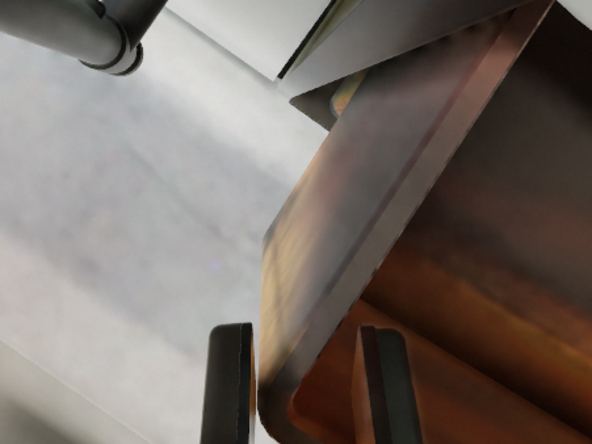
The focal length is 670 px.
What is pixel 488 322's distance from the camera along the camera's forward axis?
0.798 ft

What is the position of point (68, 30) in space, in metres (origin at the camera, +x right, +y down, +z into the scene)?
(-0.045, -0.038, 0.130)

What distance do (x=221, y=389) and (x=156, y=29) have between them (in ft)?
1.19

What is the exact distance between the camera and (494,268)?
0.786ft

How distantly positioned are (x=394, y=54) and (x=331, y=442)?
6.7 cm

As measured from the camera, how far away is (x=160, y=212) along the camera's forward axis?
1.440 ft

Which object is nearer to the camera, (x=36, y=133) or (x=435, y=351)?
(x=435, y=351)

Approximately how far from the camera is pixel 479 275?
9.44 inches

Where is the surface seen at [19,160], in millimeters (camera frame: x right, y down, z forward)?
(-179, -40, 427)

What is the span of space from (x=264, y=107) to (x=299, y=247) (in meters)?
0.29

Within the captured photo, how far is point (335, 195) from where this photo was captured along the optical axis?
150 millimetres

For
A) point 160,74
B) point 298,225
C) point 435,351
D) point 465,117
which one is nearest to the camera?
point 465,117

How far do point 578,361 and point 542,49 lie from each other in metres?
0.11

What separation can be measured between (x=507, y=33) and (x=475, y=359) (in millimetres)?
166

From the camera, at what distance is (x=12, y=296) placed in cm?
44.1

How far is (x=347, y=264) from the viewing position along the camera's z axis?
0.360ft

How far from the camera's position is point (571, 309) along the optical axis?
244 mm

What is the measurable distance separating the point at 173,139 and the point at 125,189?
0.150ft

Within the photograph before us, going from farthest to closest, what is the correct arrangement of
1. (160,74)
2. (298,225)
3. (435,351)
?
1. (160,74)
2. (435,351)
3. (298,225)

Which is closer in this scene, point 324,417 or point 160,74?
point 324,417

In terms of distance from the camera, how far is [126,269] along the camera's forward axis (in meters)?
0.44

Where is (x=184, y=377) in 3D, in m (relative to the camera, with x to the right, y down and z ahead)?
(-0.076, 0.106, 0.458)

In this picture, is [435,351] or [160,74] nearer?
[435,351]
